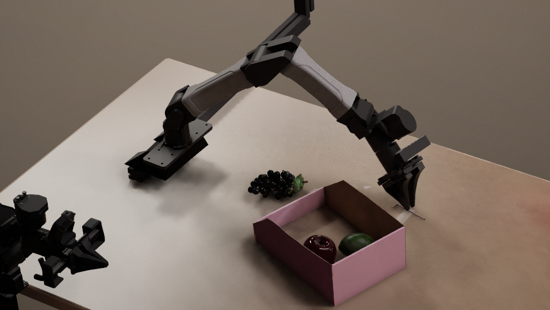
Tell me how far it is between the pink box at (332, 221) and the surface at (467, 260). around 34 centimetres
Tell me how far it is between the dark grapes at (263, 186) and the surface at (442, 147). around 47 centimetres
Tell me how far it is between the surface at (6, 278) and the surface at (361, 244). around 80 centimetres
